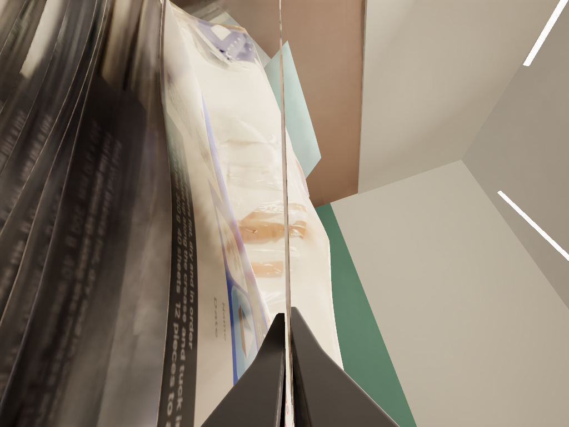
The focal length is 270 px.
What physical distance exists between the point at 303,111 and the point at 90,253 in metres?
1.545

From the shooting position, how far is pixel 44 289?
0.098 metres

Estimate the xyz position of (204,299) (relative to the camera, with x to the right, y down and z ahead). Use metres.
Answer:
(-0.048, 0.051, 0.157)

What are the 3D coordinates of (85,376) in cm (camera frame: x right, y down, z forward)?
(-8.8, 7.2, 11.8)

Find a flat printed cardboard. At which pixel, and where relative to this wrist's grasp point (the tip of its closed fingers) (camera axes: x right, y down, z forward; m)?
(212, 324), offset (-0.045, 0.024, 0.054)

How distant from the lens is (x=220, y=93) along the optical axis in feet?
2.278

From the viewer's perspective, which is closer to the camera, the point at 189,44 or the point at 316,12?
the point at 189,44

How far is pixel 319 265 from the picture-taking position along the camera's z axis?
2.003ft

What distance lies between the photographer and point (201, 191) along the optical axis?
22.3 centimetres

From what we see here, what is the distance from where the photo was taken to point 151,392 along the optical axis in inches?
6.80

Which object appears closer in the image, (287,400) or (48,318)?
(48,318)

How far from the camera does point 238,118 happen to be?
631 mm

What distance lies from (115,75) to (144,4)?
0.522 feet

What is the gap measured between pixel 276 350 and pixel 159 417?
61 mm

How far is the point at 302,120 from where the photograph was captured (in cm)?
154.5

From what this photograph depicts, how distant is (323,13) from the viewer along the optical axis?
1544 millimetres

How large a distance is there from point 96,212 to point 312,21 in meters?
1.851

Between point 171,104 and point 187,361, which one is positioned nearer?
point 187,361
